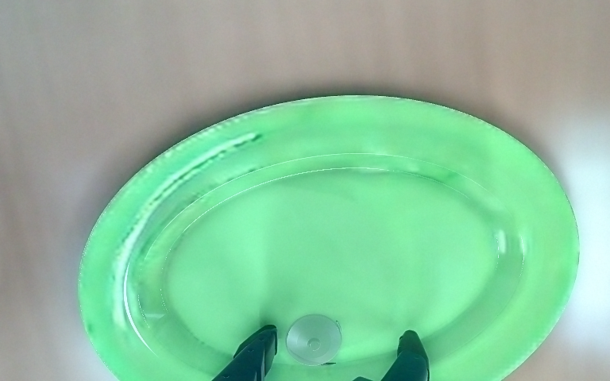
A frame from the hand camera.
depth at point (x=35, y=218): 7.1 inches
the suction cup near (x=316, y=344) z distance from camera: 7.5 inches
distance camera to point (x=449, y=345): 7.7 inches
